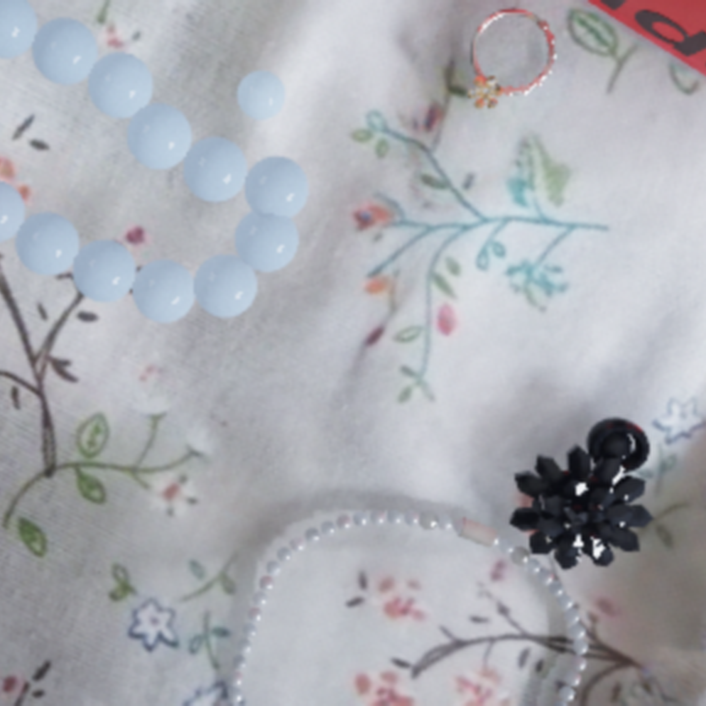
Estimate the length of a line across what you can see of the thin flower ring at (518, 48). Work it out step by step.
Real size ≈ 1.5 cm
Edges: (473, 69), (551, 34)
Size in the image = √((551 - 473)² + (69 - 34)²) = 85 px
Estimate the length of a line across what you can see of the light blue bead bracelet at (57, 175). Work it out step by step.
Real size ≈ 3.8 cm
Edges: (14, 245), (132, 54)
Size in the image = √((132 - 14)² + (245 - 54)²) = 225 px
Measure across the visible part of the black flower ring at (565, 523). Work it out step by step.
Real size ≈ 2.0 cm
Edges: (529, 497), (644, 490)
Size in the image = √((644 - 529)² + (497 - 490)²) = 115 px
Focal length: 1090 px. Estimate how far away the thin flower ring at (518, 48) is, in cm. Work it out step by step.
Depth = focal length × real size / size in the image = 1090 × 1.5 / 85 = 19.2 cm
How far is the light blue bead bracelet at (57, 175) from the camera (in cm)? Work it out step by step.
Depth = focal length × real size / size in the image = 1090 × 3.8 / 225 = 18.4 cm
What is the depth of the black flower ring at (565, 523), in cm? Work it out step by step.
Depth = focal length × real size / size in the image = 1090 × 2.0 / 115 = 19.0 cm
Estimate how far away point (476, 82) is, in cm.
18.9
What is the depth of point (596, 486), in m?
0.19
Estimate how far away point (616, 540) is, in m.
0.19
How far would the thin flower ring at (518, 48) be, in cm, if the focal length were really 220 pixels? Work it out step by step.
Depth = focal length × real size / size in the image = 220 × 1.5 / 85 = 3.9 cm
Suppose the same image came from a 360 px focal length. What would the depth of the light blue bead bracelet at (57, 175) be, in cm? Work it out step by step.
Depth = focal length × real size / size in the image = 360 × 3.8 / 225 = 6.1 cm
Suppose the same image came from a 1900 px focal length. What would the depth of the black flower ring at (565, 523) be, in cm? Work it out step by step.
Depth = focal length × real size / size in the image = 1900 × 2.0 / 115 = 33.0 cm
